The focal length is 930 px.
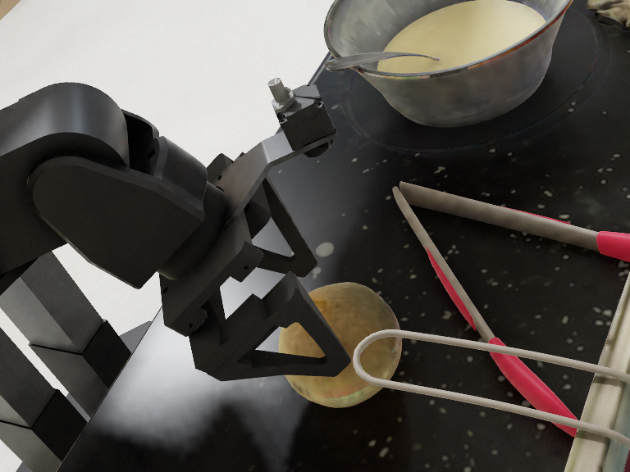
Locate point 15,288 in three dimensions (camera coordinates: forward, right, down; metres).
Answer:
(0.946, -0.301, 0.053)

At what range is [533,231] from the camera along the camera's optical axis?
0.627 m

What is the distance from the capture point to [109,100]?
489 mm

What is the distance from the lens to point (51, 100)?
46.7 centimetres

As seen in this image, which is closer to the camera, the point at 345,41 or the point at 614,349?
the point at 614,349

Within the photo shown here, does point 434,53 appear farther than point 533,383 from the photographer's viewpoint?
Yes

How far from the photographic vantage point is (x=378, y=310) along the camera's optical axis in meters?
0.562

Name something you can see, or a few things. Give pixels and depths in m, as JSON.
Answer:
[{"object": "metal utensil", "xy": [349, 61], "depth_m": 0.688}]

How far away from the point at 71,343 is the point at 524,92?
0.554 m

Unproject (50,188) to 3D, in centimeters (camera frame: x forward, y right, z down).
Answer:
(44.2, -12.5, -2.3)

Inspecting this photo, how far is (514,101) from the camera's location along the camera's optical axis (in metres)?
0.716

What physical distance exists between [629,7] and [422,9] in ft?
0.572

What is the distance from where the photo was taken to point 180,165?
47.8 centimetres

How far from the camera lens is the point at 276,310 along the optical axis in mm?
467

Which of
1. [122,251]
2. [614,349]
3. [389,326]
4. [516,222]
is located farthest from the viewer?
[516,222]

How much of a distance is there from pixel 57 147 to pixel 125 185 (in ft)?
0.118

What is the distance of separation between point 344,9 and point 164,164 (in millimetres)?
352

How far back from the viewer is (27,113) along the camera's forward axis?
0.465m
